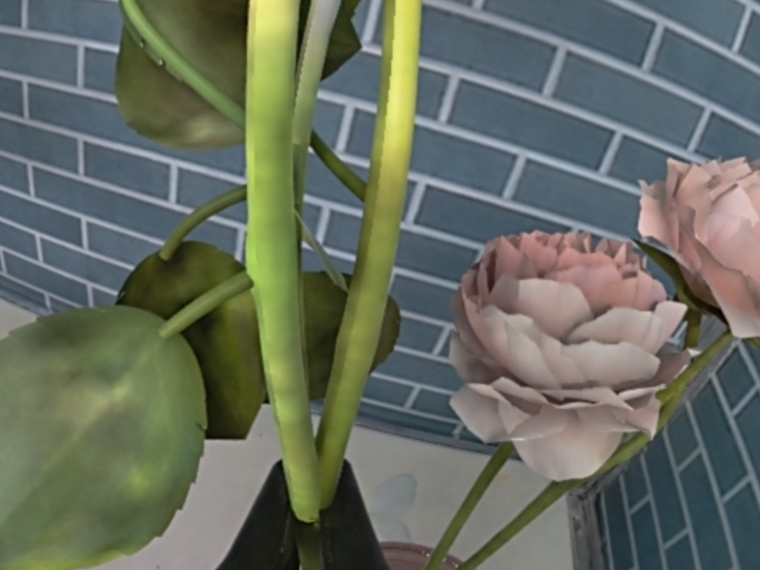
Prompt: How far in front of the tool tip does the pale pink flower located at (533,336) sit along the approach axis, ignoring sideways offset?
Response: 2.7 cm.

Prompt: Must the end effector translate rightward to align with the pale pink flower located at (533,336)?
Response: Yes.

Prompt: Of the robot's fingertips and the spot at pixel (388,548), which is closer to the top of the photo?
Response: The robot's fingertips.

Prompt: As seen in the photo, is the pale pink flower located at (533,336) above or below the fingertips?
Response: Above.

